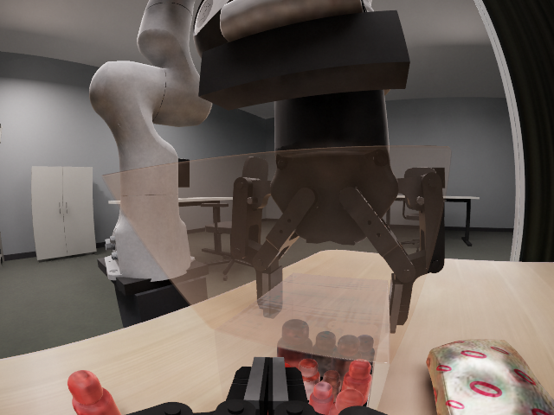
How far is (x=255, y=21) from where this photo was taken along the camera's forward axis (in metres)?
0.08

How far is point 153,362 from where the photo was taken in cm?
17.6

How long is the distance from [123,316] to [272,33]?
0.52 meters

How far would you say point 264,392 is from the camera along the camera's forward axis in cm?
6.8

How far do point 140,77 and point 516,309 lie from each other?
2.165ft

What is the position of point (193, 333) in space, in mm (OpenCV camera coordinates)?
(-92, 138, 238)

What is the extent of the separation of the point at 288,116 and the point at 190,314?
0.27 metres

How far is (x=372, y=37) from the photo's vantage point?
0.07 m

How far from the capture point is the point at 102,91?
0.968ft

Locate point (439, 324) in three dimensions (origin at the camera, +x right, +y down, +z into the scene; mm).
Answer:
(188, 136, 223)

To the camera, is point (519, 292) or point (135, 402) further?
point (519, 292)

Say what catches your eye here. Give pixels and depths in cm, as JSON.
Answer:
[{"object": "clear box", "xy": [318, 255], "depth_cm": 4.8}]

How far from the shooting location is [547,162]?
323 mm

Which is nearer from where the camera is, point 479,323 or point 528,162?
point 479,323

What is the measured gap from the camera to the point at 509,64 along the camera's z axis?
13.93 inches

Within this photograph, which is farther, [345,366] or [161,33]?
[161,33]

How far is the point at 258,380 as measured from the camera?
0.08 metres

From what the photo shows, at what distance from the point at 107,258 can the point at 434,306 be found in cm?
59.8
